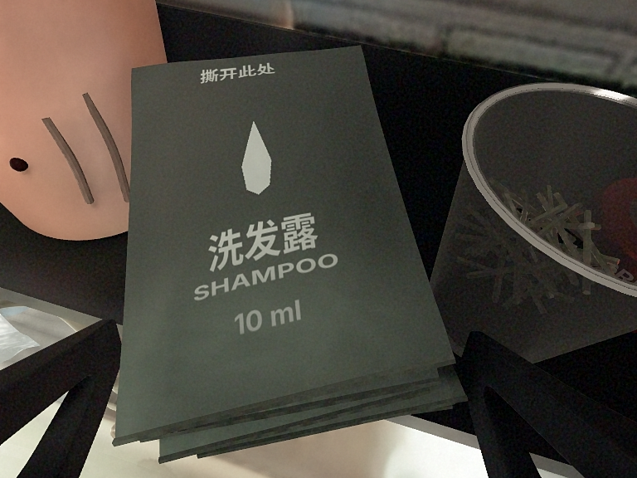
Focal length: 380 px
Robot self-check: advance 1.3cm in gripper direction; still short of the surface at 39,71? Write 1 for yes and 0 for no. 1
Distance between end-effector fingertips and the surface at 38,211? about 10cm
Does the hand's line of travel pass the surface at 22,15 at a distance of 5cm or less? Write 1 for yes and 0 for no. 0
What planar move lines the claw up with the surface at 39,71, no forward motion? left: 6cm, then up: 7cm
